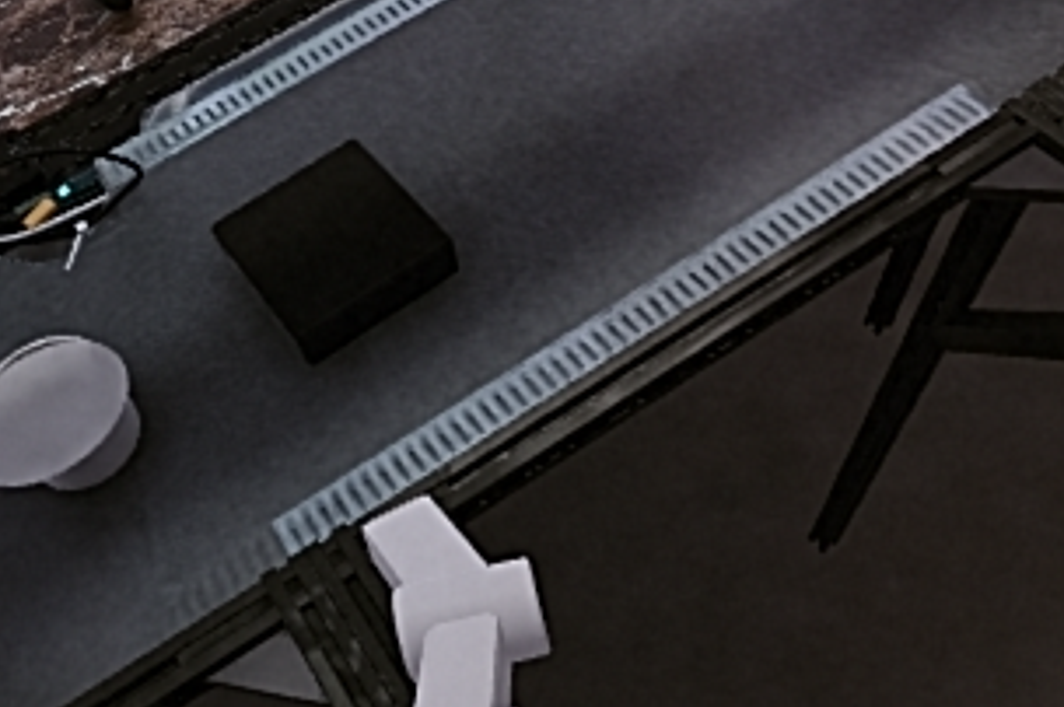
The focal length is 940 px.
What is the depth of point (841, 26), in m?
0.699
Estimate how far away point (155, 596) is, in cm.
57.8
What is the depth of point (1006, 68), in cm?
65.6
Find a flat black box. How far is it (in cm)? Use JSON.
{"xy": [299, 250], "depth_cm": 63.7}
